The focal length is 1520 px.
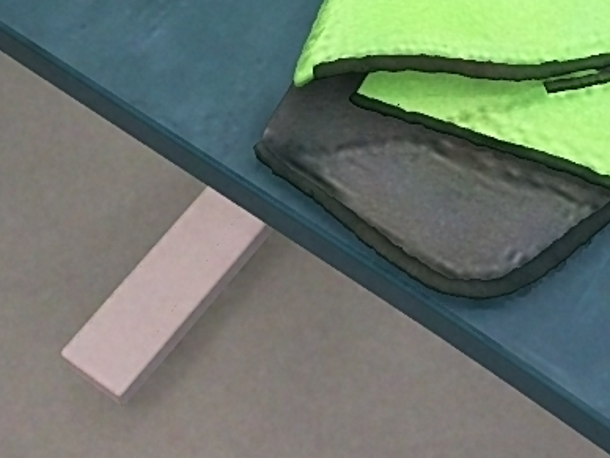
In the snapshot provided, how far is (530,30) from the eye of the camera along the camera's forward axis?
60.3 centimetres

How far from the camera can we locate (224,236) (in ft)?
4.610

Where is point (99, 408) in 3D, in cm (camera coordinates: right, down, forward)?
(-17.9, 15.6, 136.8)

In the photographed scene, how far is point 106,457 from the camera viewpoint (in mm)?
1347

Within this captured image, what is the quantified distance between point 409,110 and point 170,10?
118mm

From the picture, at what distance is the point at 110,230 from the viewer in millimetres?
1449

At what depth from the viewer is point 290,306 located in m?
1.402

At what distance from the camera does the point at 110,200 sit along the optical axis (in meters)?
1.464

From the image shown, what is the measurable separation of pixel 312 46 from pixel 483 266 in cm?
10.9

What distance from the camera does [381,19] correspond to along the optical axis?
59.5 cm

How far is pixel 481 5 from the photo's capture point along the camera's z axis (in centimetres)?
60.4

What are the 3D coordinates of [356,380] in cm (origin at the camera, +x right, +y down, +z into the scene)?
(4.6, 13.4, 136.6)

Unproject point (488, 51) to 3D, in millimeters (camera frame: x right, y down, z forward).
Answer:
(72, -70, 595)

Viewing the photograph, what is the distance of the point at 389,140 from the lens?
603 mm
